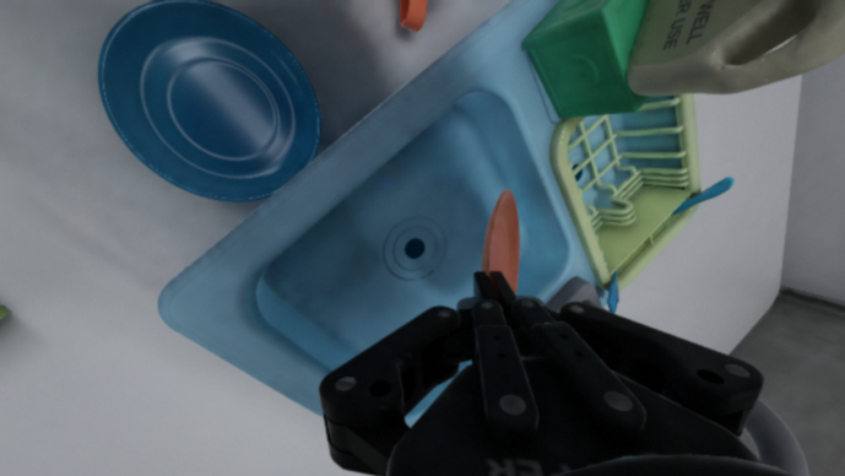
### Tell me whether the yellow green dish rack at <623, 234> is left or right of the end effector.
Right.

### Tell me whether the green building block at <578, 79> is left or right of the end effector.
Right.

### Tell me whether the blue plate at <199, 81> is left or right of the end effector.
Left.

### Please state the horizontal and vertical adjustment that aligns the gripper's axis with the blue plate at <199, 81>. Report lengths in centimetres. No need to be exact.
Left by 15 centimetres / up by 11 centimetres.

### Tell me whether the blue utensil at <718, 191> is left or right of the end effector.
Right.

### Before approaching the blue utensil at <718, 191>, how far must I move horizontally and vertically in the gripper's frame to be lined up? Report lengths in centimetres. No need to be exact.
Right by 24 centimetres / up by 3 centimetres.

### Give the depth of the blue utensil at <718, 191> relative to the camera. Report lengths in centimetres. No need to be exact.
29 centimetres.

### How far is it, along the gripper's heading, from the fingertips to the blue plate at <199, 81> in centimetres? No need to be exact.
4 centimetres.

